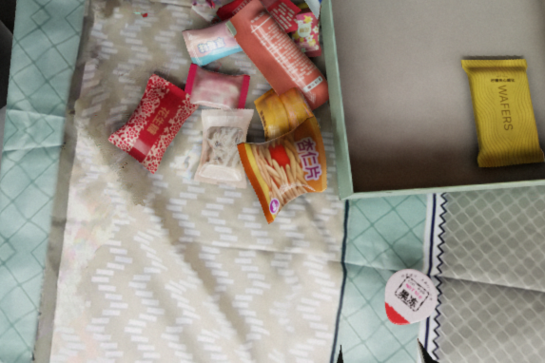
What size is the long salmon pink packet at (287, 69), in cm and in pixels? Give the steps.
True size ≈ 11.5 cm
Endpoints: (238, 11), (318, 106)
Size in the image = √((318 - 238)² + (106 - 11)²) = 124 px
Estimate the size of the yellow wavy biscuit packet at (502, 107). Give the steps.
True size ≈ 10.2 cm
Endpoints: (494, 60), (512, 165)
Size in the image = √((512 - 494)² + (165 - 60)²) = 107 px
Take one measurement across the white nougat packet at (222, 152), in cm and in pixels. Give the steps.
True size ≈ 7.1 cm
Endpoints: (220, 185), (227, 108)
Size in the image = √((227 - 220)² + (185 - 108)²) = 77 px
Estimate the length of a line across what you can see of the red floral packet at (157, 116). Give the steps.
True size ≈ 7.7 cm
Endpoints: (131, 156), (177, 87)
Size in the image = √((177 - 131)² + (156 - 87)²) = 83 px
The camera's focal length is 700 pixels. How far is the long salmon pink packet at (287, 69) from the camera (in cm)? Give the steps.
Distance from the camera = focal length · true size / size in the image = 700 · 11.5 / 124 = 64.9 cm
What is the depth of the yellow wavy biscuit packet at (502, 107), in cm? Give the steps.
Distance from the camera = focal length · true size / size in the image = 700 · 10.2 / 107 = 66.7 cm
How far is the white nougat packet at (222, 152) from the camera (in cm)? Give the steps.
Distance from the camera = focal length · true size / size in the image = 700 · 7.1 / 77 = 64.5 cm
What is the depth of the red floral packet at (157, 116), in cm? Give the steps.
Distance from the camera = focal length · true size / size in the image = 700 · 7.7 / 83 = 64.9 cm
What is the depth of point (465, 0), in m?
0.68
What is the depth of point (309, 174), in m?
0.60
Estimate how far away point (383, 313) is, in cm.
62.2
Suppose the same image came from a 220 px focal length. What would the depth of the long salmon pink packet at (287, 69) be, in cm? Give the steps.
Distance from the camera = focal length · true size / size in the image = 220 · 11.5 / 124 = 20.4 cm
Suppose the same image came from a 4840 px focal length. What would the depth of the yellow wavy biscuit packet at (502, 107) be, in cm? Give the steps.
Distance from the camera = focal length · true size / size in the image = 4840 · 10.2 / 107 = 461.4 cm
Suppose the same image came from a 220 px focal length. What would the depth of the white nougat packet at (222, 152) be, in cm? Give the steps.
Distance from the camera = focal length · true size / size in the image = 220 · 7.1 / 77 = 20.3 cm
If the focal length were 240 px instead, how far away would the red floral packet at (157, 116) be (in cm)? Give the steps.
Distance from the camera = focal length · true size / size in the image = 240 · 7.7 / 83 = 22.3 cm
